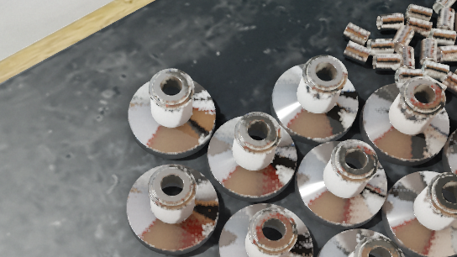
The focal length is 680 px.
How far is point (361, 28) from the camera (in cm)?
45.7
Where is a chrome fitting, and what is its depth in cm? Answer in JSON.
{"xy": [151, 110], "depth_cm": 42.0}
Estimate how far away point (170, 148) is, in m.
0.421
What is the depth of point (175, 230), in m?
0.398
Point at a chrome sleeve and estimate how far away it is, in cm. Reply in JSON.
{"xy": [359, 37], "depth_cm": 45.4}
